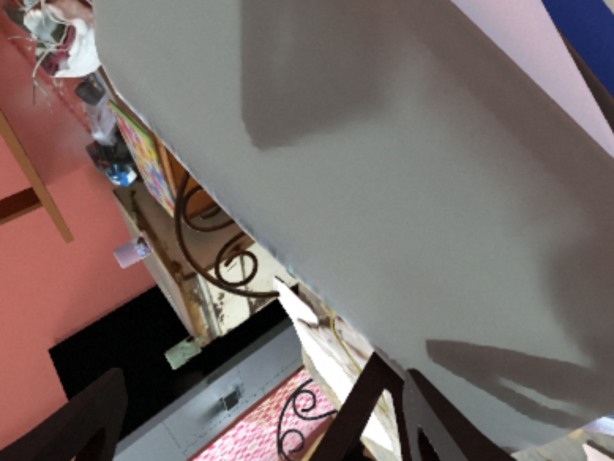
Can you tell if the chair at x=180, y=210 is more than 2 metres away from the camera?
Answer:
Nope.
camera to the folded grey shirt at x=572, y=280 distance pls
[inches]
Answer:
Around 2.6 inches.
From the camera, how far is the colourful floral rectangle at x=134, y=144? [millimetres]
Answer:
Around 1203 millimetres.
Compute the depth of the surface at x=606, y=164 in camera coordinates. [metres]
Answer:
Around 0.061 metres.
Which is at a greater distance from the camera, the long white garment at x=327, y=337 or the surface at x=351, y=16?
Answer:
The long white garment at x=327, y=337.
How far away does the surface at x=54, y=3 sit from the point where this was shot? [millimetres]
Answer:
Around 778 millimetres.
